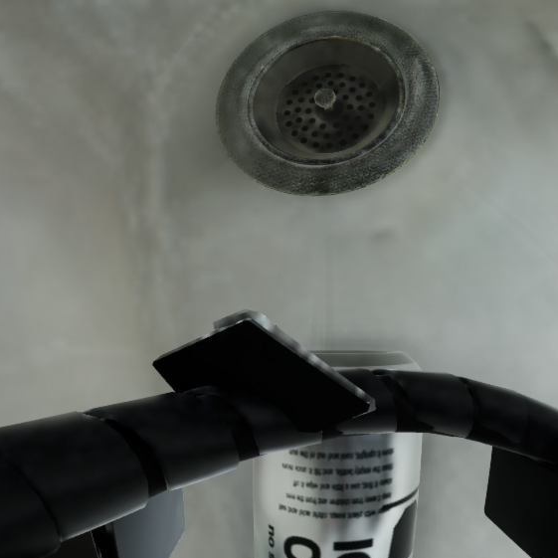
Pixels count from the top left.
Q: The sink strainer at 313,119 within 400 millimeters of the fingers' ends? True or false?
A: true
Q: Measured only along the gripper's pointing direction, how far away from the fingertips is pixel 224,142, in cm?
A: Pixel 224,142: 8.2 centimeters.
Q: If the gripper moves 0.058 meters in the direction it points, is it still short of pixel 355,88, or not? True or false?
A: true
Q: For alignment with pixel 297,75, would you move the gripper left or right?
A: My answer: left.
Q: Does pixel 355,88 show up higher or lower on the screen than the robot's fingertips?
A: In the camera image, pixel 355,88 appears higher than the robot's fingertips.
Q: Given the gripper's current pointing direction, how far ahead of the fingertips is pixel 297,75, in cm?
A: Roughly 8.9 centimeters ahead of the tips.
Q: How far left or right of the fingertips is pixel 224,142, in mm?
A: Roughly 50 millimeters to the left.
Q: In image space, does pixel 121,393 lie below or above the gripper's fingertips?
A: Pixel 121,393 appears above the gripper's fingertips in the photo.
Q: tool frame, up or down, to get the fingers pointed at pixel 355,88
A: Go up.
